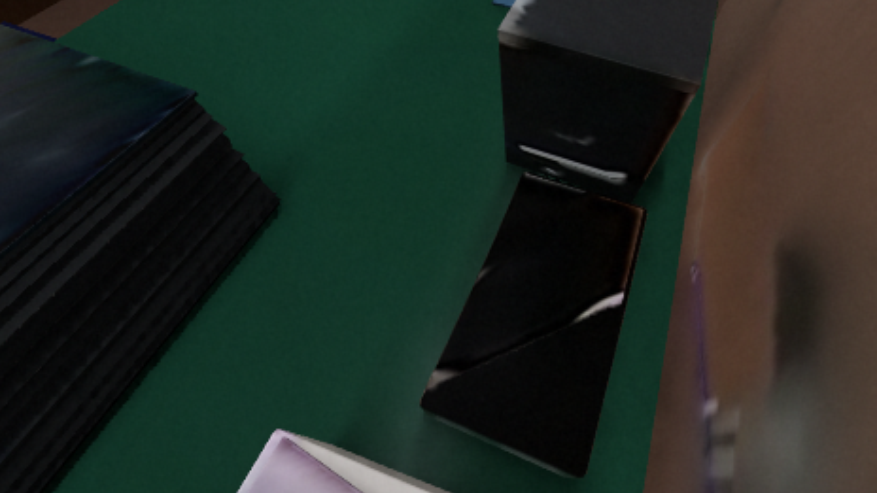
Give your best guess for how wide the black power supply is.
[1] 9cm
[2] 13cm

2

how long is the black power supply
[1] 6cm
[2] 12cm
[3] 52cm
[4] 25cm

4

